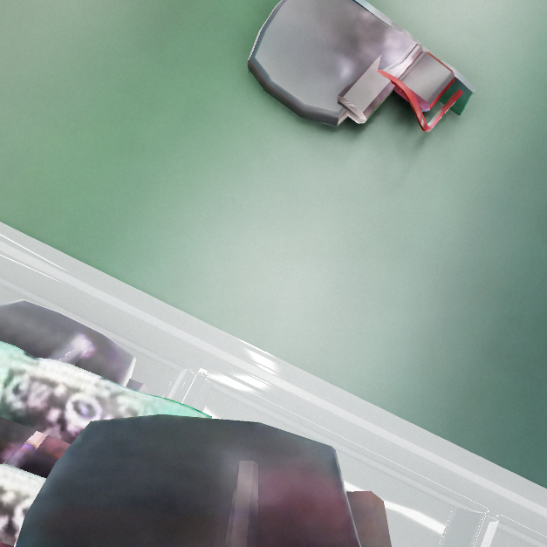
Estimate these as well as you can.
- From this vantage point, how far off is the point at (224, 31)?
- around 30.3cm
- What's the z-distance of the point at (347, 93) from the camera?
- around 27.9cm
- How far is the point at (361, 73) away from the point at (406, 210)?
- around 5.2cm
- I want to know how far the point at (264, 228) is from the camera.
- around 28.3cm
